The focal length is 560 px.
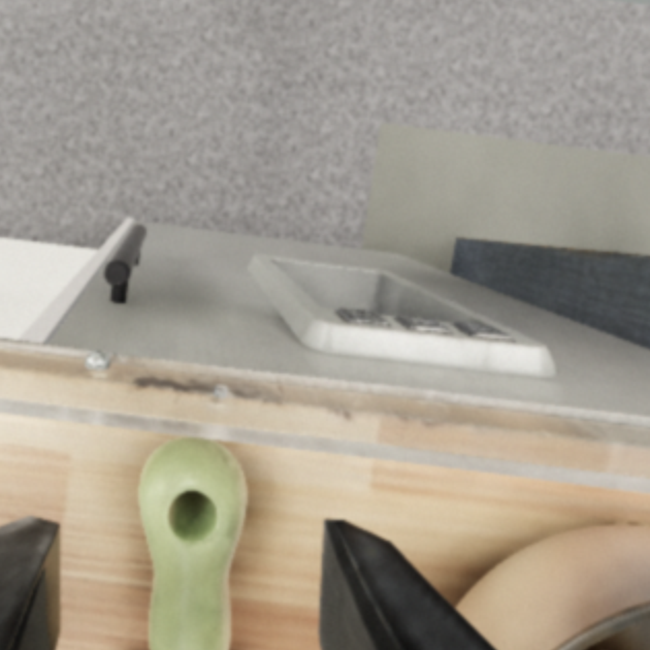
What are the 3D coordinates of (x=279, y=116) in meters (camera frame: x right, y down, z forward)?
(-0.067, -0.277, 0.683)

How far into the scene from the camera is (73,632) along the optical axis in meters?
0.14

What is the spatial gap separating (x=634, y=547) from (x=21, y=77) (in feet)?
2.31

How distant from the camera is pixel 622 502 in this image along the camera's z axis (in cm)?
16.5

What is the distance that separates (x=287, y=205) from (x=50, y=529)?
0.65 meters

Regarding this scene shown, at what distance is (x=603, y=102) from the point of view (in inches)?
31.36

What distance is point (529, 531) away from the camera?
16.1 centimetres

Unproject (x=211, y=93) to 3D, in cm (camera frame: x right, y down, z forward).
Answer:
(-15.0, -30.2, 65.0)

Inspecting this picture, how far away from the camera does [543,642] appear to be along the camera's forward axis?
0.14m

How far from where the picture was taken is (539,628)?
0.14m

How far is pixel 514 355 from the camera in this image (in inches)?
11.29

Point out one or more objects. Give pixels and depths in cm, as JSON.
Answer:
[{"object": "slotted spatula", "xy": [188, 483], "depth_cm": 11.6}]

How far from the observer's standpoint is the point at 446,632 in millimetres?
94

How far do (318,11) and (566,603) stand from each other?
691 millimetres
